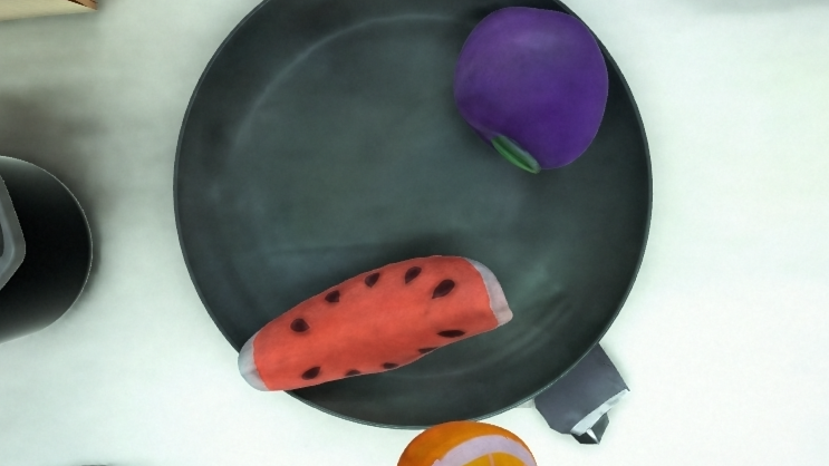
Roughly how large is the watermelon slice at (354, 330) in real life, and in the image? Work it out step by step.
Real span ≈ 12.8 cm
Edge pixels: (242, 376), (494, 274)
Span in pixels = √((494 − 242)² + (376 − 274)²) = 272 px
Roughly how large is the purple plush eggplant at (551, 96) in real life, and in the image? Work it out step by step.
Real span ≈ 7.7 cm
Edge pixels: (469, 34), (597, 131)
Span in pixels = √((597 − 469)² + (131 − 34)²) = 161 px
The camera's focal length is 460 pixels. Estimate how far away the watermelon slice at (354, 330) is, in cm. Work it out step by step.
Depth = focal length × real span ÷ span in pixels = 460 × 12.8 ÷ 272 = 21.6 cm
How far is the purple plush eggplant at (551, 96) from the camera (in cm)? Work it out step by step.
Depth = focal length × real span ÷ span in pixels = 460 × 7.7 ÷ 161 = 22.0 cm
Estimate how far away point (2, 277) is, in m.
0.21
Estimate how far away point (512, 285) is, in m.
0.27
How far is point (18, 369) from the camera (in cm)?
28.4
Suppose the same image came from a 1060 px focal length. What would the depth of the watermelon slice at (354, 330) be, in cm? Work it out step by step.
Depth = focal length × real span ÷ span in pixels = 1060 × 12.8 ÷ 272 = 49.9 cm
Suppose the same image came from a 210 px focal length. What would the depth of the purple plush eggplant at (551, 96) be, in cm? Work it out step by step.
Depth = focal length × real span ÷ span in pixels = 210 × 7.7 ÷ 161 = 10.0 cm
